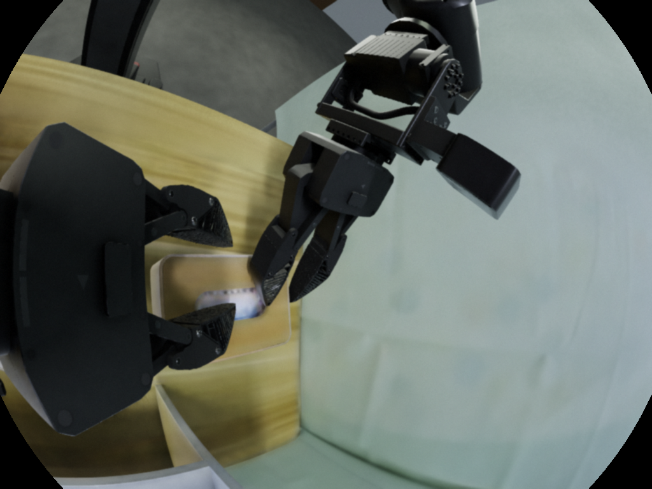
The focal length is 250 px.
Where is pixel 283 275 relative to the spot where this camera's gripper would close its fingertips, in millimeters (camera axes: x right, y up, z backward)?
(41, -2, -26)

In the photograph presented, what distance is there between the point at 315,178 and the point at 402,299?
0.210 metres

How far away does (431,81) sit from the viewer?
0.137m

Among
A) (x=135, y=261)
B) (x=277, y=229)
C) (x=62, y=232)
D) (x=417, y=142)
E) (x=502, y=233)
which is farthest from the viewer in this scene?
(x=502, y=233)

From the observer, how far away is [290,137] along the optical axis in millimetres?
599

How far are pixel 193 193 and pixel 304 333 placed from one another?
1.154 feet

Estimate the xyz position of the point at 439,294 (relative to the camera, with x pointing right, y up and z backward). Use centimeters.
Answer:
(13.8, -6.1, -27.4)

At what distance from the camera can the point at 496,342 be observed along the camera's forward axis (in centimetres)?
21.3

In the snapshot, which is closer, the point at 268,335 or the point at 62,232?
the point at 62,232

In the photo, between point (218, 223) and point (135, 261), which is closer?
point (135, 261)

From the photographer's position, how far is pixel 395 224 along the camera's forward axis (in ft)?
1.083

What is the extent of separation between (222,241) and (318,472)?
38.7 cm

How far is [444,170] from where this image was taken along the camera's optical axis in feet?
0.417

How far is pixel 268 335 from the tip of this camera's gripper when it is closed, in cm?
8.8

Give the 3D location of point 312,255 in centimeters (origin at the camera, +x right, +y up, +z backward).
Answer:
(-1.4, -1.1, -25.4)

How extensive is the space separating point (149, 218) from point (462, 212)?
304 millimetres

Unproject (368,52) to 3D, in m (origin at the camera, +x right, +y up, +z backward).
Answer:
(0.034, 0.153, -0.153)

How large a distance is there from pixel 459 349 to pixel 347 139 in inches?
9.94

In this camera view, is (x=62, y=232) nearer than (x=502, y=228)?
Yes

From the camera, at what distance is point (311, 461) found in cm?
30.6

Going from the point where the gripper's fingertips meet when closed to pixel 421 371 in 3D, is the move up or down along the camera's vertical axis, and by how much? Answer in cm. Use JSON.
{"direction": "down", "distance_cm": 13.2}

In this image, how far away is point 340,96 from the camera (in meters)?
0.199

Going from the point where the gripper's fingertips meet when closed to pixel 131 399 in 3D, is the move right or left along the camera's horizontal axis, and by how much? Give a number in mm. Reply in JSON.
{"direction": "right", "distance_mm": 20}

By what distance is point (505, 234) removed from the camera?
228mm

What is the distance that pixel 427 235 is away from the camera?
29.7 centimetres

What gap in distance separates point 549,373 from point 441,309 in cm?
15.7

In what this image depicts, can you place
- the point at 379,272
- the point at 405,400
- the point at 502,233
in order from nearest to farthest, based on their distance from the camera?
1. the point at 502,233
2. the point at 405,400
3. the point at 379,272
